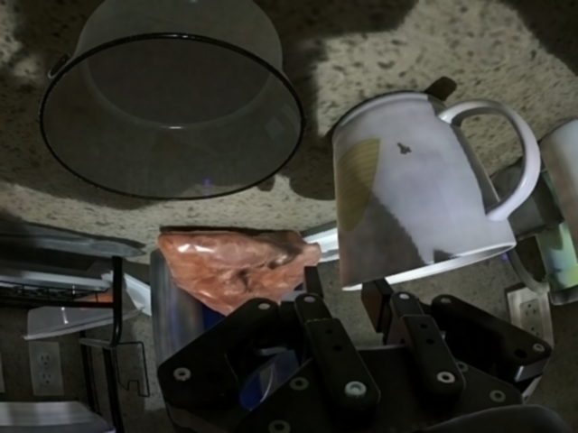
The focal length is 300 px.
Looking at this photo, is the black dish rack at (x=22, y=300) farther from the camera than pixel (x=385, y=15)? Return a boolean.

True

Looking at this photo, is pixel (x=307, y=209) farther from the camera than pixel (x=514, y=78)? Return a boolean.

True

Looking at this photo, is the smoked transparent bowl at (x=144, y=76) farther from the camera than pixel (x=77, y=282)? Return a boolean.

False

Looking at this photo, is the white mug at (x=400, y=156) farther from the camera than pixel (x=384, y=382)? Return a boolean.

True

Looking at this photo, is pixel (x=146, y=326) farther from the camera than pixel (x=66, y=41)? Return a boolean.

True

